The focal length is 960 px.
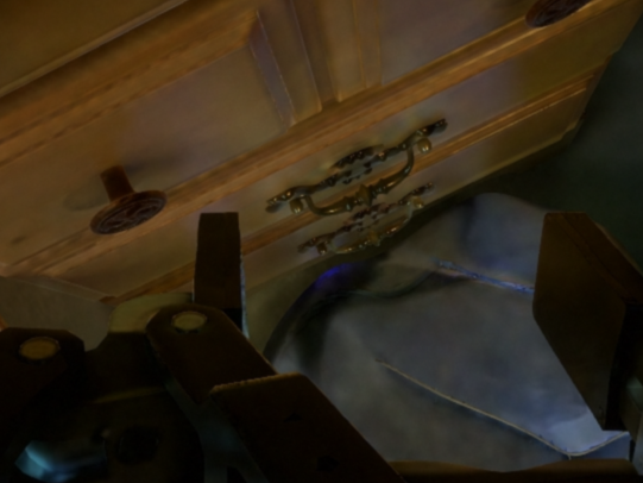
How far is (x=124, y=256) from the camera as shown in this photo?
49.0cm

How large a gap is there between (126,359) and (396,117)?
364 mm

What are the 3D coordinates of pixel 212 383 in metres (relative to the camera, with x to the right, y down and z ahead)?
(-0.012, 0.016, 0.109)

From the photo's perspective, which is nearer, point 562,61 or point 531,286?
point 562,61

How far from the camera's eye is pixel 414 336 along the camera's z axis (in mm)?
694

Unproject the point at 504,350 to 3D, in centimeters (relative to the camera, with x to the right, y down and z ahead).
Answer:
(12.5, 7.4, 65.9)

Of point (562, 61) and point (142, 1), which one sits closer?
point (142, 1)

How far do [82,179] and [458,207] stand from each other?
1.469ft

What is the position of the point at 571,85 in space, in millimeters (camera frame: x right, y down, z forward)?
(159, -100, 617)

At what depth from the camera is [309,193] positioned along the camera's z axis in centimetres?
52.0

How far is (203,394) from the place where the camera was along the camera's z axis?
4.18 inches

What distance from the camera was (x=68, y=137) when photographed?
0.318 meters

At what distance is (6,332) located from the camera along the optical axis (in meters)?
0.118

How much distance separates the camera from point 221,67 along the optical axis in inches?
12.71

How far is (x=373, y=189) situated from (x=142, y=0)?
0.294 metres

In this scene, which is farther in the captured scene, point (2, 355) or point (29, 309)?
point (29, 309)

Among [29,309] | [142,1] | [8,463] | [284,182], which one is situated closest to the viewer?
[8,463]

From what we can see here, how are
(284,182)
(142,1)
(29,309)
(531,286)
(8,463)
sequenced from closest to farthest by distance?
(8,463), (142,1), (284,182), (531,286), (29,309)

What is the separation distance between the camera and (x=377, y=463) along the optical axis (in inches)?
3.56

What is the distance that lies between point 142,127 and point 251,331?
21.33 inches

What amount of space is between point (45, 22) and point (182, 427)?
155mm

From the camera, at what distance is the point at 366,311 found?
73.1 cm

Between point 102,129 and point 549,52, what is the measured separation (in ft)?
0.853
